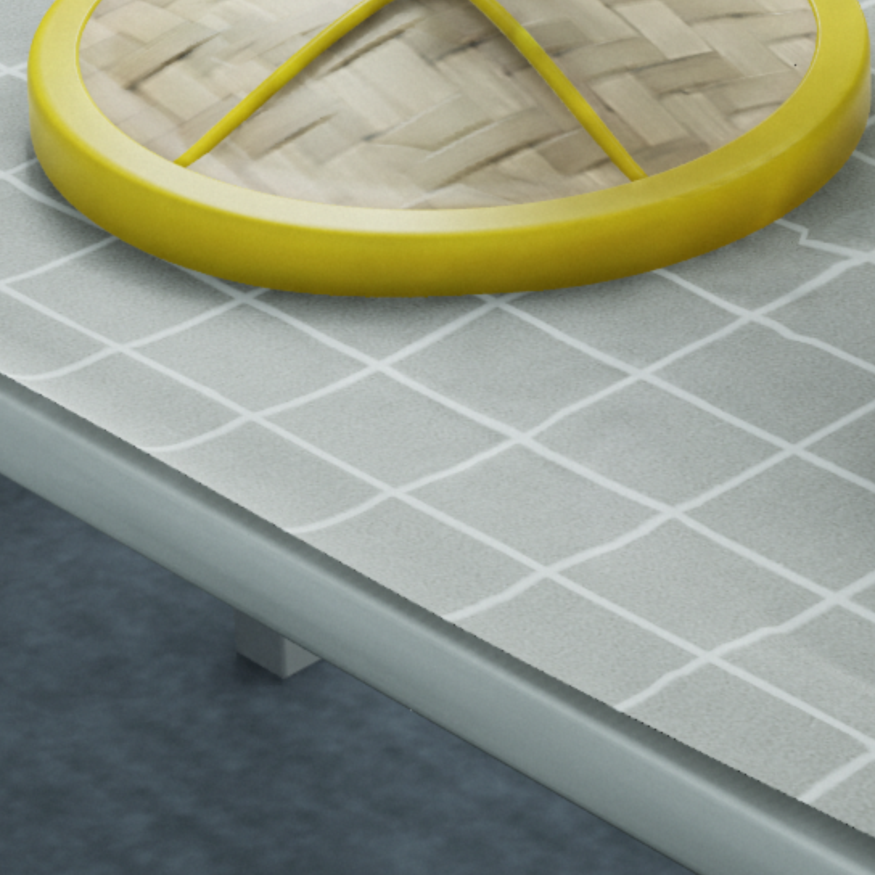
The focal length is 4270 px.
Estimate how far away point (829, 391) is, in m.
0.969
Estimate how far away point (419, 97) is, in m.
1.051
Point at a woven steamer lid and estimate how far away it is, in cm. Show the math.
Pixel: (504, 148)
Edge pixels: (27, 85), (869, 85)
Apparent span = 869 - 27 = 842 px
Real span ≈ 21.3 cm
Depth = focal length * real span / apparent span = 4270 * 21.3 / 842 = 108.0 cm
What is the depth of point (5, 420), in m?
0.998
